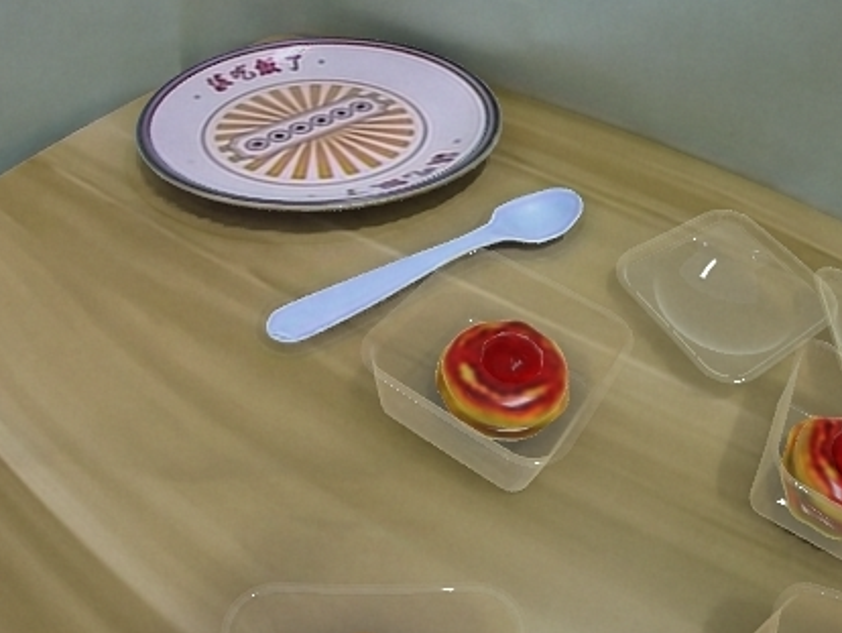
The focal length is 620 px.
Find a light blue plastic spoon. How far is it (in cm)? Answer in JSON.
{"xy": [566, 204], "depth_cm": 27.7}
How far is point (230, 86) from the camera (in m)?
0.36
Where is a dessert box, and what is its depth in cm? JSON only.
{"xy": [818, 518], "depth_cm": 14.5}
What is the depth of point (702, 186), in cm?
30.3
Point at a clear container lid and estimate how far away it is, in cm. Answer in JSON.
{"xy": [727, 257], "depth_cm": 24.1}
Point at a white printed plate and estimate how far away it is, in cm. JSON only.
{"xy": [377, 137], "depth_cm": 32.1}
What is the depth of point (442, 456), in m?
0.19
